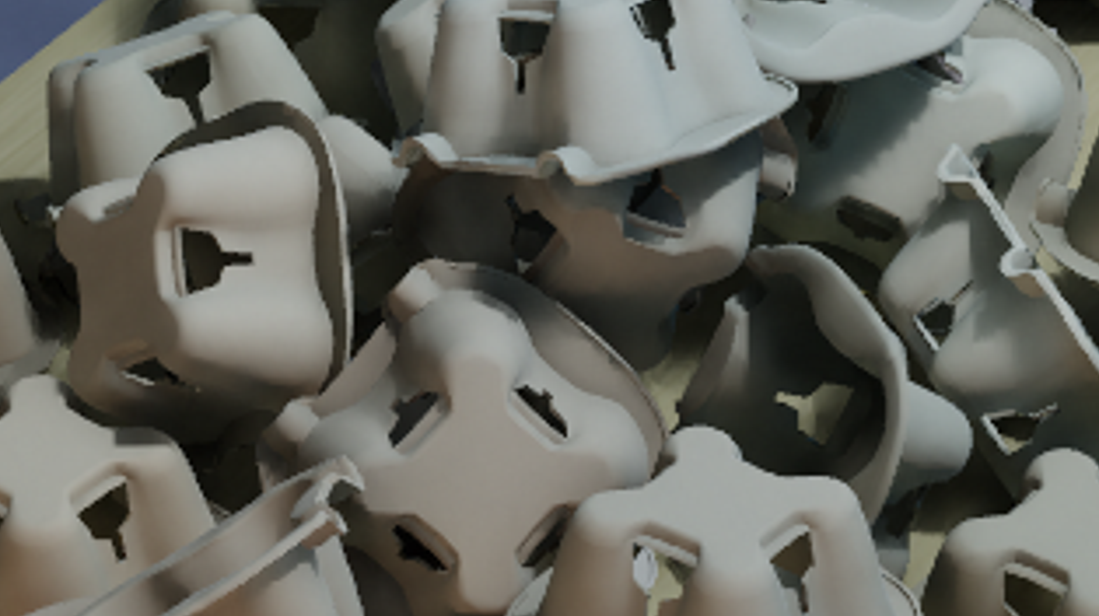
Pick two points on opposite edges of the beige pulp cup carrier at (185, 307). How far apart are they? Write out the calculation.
Actual size ≈ 9.9 cm
Opposite edges: (66, 376), (346, 216)
Size in pixels = sqrt((346 - 66)^2 + (376 - 216)^2) = 322 px
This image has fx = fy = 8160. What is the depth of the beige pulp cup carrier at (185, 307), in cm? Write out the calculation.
Depth = focal length * actual size / size in pixels = 8160 * 9.9 / 322 = 250.9 cm
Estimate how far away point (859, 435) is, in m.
2.480
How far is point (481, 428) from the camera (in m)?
2.363
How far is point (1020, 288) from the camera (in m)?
2.445
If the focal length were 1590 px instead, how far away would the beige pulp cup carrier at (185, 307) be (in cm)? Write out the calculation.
Depth = focal length * actual size / size in pixels = 1590 * 9.9 / 322 = 48.9 cm
